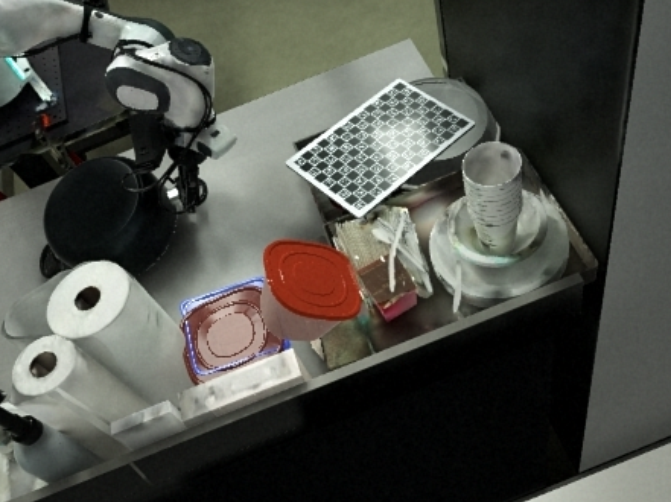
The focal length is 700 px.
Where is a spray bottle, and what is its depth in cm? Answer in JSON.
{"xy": [61, 455], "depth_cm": 103.7}
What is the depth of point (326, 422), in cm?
115.2
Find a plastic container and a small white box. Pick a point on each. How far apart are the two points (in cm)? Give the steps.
Plastic container: at (283, 329), depth ≈ 109.0 cm
Small white box: at (163, 416), depth ≈ 100.9 cm
Gap across the image ≈ 20.3 cm
Depth gap = 109.0 - 100.9 = 8.1 cm
Total distance = √(gap across the image² + depth gap²) = √(20.3² + 8.1²) = 21.9 cm
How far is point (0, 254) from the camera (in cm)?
148.3
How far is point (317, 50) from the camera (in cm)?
308.1
